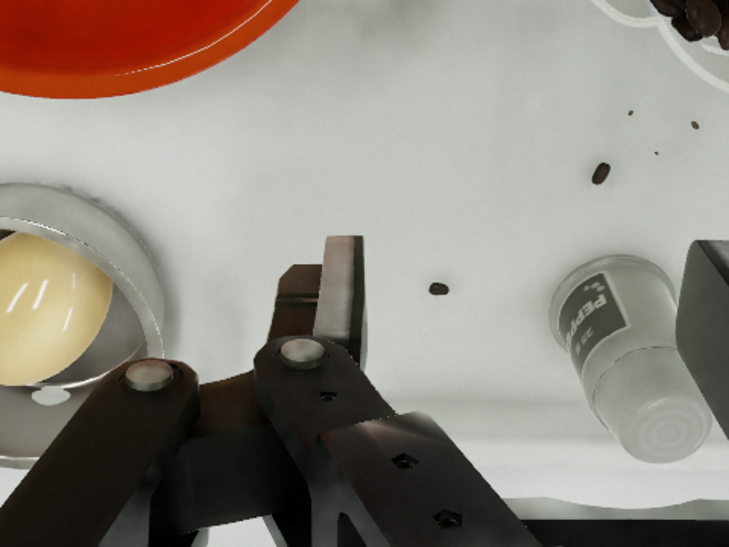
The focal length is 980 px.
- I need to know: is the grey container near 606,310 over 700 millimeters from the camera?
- nope
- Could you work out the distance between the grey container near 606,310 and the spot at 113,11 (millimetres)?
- 181 millimeters
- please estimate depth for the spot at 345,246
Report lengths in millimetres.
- 157 millimeters
